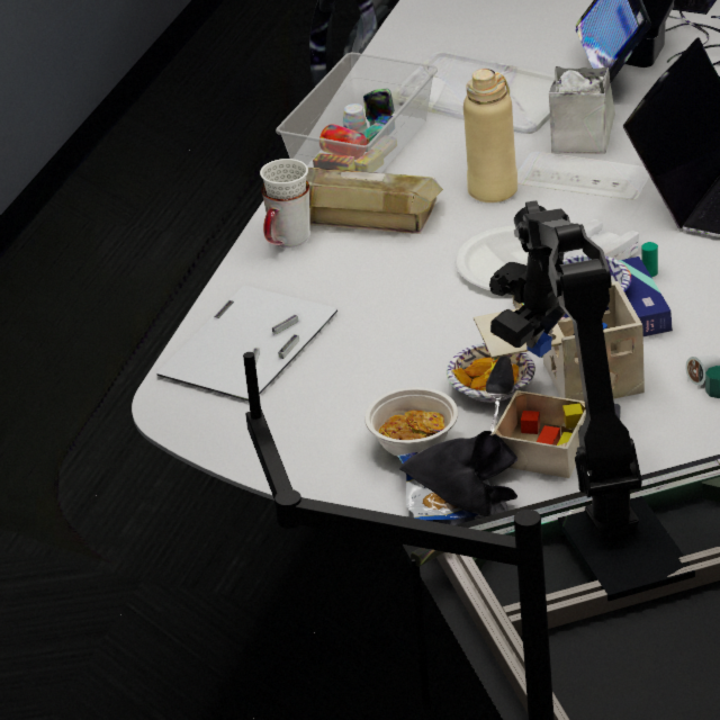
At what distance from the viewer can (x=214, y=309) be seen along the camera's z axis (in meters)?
4.964

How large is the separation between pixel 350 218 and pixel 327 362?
43.2cm

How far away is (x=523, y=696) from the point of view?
152.92 inches

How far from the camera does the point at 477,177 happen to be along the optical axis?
5159 mm

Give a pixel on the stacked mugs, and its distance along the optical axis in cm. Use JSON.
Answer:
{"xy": [280, 218], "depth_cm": 506.6}

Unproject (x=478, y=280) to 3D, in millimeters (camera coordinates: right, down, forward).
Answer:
(213, -143, 4941)

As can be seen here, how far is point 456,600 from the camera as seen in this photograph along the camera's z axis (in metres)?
4.104

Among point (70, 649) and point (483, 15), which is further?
point (483, 15)

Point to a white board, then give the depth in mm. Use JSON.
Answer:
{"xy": [221, 374], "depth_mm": 4781}

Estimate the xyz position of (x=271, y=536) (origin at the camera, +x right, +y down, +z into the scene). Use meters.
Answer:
(-0.182, 0.363, 5.663)

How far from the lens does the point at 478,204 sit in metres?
5.184

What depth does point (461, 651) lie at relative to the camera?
13.185 ft

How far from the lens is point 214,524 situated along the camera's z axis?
570.8 cm

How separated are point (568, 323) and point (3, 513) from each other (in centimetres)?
160.5

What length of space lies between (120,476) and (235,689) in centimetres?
74.9

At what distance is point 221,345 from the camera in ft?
15.915

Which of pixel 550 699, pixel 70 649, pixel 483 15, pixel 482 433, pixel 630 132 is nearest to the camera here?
pixel 550 699

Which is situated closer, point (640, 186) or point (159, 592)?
point (640, 186)

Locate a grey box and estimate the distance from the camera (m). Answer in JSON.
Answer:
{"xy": [570, 107], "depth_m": 5.242}

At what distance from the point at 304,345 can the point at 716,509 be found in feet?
3.007
